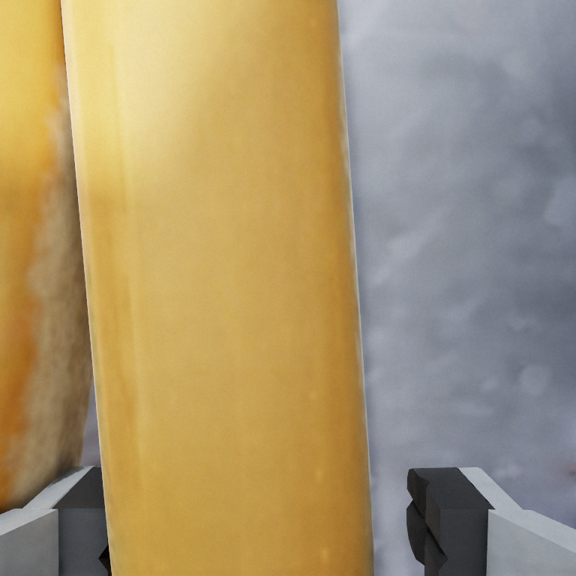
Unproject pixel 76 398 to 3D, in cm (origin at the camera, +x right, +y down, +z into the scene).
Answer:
(-4.4, 2.3, 7.9)

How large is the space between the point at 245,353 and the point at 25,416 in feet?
0.142

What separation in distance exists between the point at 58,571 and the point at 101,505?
0.013 meters

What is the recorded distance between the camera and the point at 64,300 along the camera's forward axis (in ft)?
0.229

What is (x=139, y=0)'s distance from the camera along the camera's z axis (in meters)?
0.051

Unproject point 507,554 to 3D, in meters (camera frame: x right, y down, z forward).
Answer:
(0.036, 0.044, 0.062)

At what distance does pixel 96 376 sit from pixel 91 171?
3.1 cm

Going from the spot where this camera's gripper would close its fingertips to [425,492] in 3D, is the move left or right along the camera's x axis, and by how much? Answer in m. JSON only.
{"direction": "right", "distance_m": 0.030}

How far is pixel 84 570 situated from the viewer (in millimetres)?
65

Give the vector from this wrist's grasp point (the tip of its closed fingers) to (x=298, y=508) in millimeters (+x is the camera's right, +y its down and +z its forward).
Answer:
(4, -15, -30)

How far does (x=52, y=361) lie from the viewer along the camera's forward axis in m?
0.069

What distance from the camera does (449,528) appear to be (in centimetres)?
6.6

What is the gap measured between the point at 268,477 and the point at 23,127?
64mm

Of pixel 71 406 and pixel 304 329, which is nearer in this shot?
pixel 304 329

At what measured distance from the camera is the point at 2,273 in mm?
59

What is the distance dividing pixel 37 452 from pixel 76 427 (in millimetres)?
13

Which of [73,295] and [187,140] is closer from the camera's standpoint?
[187,140]

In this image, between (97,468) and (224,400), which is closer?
(224,400)

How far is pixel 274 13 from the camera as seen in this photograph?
0.053 m

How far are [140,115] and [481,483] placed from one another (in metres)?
0.087

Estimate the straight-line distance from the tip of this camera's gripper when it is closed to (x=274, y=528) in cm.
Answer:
3.3

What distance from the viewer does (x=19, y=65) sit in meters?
0.057

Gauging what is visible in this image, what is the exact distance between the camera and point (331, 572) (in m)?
0.056

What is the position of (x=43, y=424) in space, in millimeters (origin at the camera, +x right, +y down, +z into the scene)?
(-45, 25, 69)
